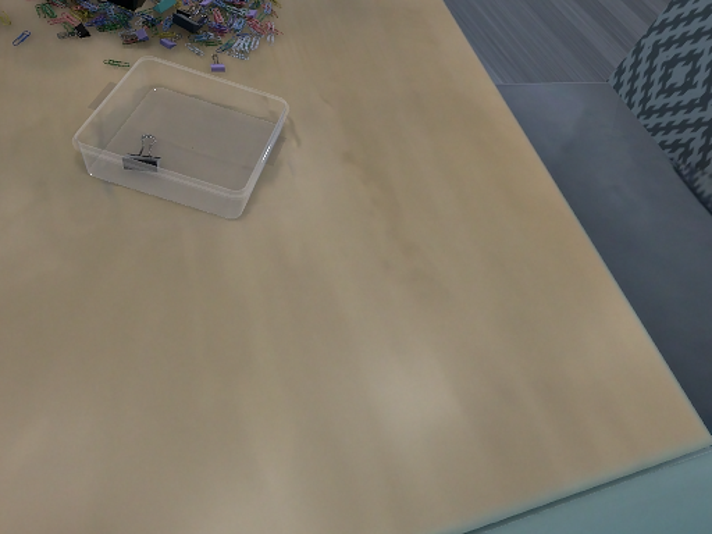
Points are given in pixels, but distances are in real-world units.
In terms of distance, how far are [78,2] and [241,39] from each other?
19.6 centimetres

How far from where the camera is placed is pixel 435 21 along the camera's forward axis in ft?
2.502

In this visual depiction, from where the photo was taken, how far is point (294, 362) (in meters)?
0.417

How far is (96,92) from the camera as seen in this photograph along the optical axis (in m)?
0.537

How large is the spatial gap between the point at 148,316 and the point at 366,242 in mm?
218

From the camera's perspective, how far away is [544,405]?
0.444 m

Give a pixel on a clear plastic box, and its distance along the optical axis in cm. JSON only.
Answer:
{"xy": [153, 88], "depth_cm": 55.7}

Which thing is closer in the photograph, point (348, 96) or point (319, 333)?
point (319, 333)

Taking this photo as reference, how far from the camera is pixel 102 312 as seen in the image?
0.406m

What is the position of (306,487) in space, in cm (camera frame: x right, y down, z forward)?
(-3.7, 16.6, 36.6)

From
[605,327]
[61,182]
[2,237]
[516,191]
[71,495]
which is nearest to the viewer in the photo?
[71,495]

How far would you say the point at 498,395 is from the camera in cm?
44.0

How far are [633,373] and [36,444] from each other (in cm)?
52.1

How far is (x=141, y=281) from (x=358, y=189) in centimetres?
24.2

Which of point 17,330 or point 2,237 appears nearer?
point 17,330

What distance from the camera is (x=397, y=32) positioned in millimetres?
723

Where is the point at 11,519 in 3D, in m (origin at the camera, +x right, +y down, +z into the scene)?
(-0.226, 0.166, 0.320)

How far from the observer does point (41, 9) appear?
1.940ft
